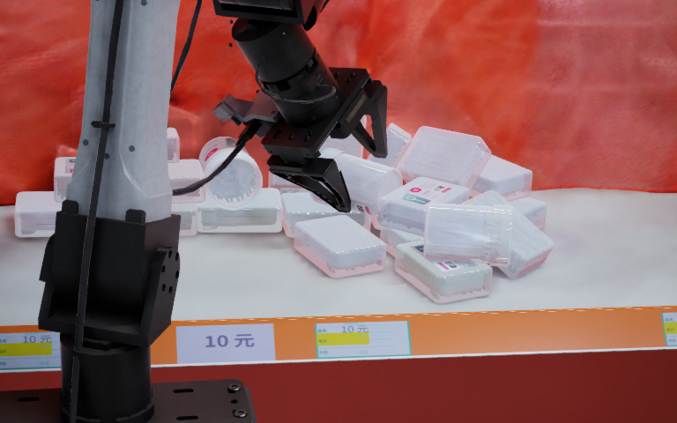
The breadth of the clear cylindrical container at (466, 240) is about six centimetres.
